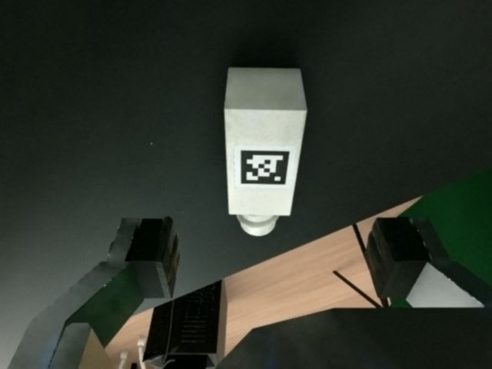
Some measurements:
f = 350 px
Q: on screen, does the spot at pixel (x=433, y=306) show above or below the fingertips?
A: Below
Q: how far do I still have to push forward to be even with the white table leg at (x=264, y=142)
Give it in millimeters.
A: 42 millimeters
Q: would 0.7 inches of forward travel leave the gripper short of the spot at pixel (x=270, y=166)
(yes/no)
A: Yes
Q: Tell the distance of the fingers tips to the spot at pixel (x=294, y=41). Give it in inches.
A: 3.1 inches
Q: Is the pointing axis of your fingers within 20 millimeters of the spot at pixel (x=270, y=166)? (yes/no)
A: Yes
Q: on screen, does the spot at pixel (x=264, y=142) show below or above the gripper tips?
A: Above
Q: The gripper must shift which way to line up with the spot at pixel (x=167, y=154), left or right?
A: Left
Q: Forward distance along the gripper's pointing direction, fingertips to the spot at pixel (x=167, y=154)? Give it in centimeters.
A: 7.7 centimeters
